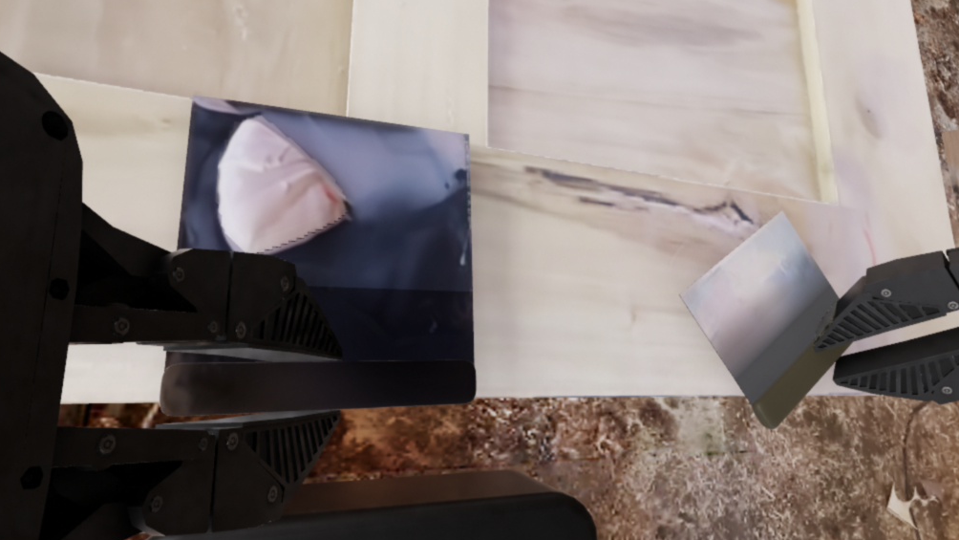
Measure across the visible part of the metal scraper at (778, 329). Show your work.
Real span: about 9.5 cm
Endpoints: (729, 253), (814, 384)
Span in the image = sqrt((814 - 729)^2 + (384 - 253)^2) = 156 px
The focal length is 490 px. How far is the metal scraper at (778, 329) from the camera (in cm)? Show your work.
Depth = focal length * real span / span in the image = 490 * 9.5 / 156 = 29.8 cm
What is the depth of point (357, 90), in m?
0.26
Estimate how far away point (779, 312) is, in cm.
30.8
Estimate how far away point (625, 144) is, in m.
0.33
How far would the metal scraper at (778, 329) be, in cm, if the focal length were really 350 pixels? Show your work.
Depth = focal length * real span / span in the image = 350 * 9.5 / 156 = 21.3 cm
